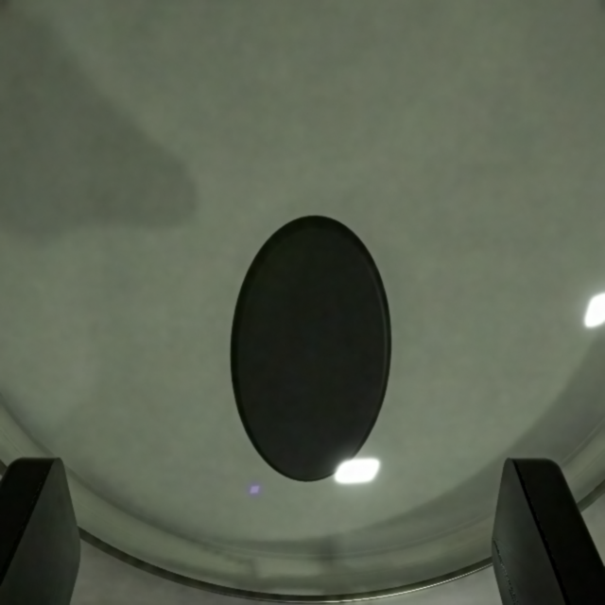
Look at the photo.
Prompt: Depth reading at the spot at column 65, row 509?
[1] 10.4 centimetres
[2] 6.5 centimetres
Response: 1

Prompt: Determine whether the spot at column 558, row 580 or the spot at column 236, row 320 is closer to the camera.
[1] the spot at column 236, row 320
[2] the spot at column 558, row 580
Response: 2

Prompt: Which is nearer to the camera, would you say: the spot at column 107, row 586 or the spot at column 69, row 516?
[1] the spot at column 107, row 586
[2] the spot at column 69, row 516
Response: 2

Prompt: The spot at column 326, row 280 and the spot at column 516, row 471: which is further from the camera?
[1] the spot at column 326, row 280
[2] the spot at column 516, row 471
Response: 1

